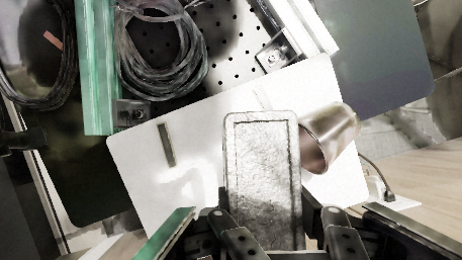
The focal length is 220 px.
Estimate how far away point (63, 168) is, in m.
0.35
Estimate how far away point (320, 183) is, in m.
0.29
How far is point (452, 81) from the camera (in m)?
1.03
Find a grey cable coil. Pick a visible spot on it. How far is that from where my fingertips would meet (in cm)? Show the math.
Where the fingertips would meet: pixel (260, 196), depth ≈ 16.9 cm
Grey cable coil: pixel (171, 6), depth ≈ 29.4 cm
Forward = object depth − fingertip depth = 29.4 − 16.9 = 12.5 cm
Right of the fingertips ≈ -8.9 cm
Down from the fingertips ≈ -22.7 cm
Distance = √(forward² + right² + down²) = √(12.5² + (-8.9)² + (-22.7)²) = 27.4 cm
